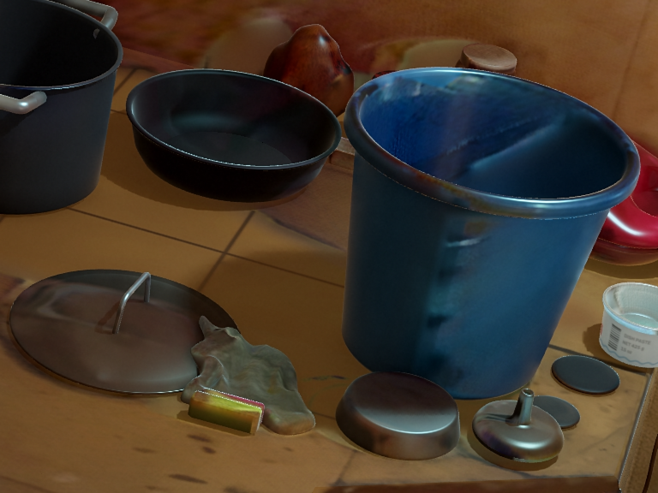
Q1. How far are the dark pot lid @ x=126, y=332 and the grey cloth @ x=272, y=386 from each other?
A1. approx 0.17 metres

Q2. Tell me how far into the scene the blue plastic bucket @ x=463, y=288 sits, measured from the camera.
A2. Roughly 2.52 metres from the viewpoint.

Q3. Could you estimate how far the black pan @ x=251, y=159 is from the camera?
A3. Somewhere near 3.01 metres.

Q4. Camera distance of the large black burner cap @ x=591, y=382?
A4. Depth: 2.68 metres.

Q5. Range to the grey cloth @ x=272, y=386?
A5. The grey cloth @ x=272, y=386 sits about 2.54 metres away.

Q6. Camera distance of the dark pot lid @ x=126, y=332?
A6. Somewhere near 2.57 metres.

